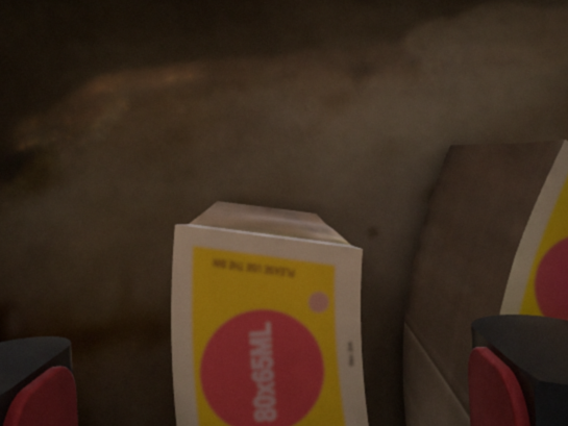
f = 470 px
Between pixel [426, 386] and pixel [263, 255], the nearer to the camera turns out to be pixel [263, 255].
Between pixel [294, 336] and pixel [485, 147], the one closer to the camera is pixel [294, 336].
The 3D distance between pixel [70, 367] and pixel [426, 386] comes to sixteen centimetres.
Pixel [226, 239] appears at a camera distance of fourteen centimetres.
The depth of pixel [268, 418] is fourteen centimetres.
